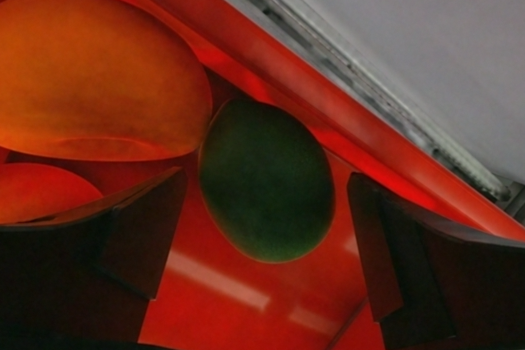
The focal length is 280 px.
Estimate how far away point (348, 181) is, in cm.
14.6
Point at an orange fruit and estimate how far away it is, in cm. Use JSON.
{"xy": [12, 58], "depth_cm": 7.8}
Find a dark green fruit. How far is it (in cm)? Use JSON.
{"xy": [246, 190], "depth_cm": 11.6}
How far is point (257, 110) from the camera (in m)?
0.125
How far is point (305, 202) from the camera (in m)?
0.121
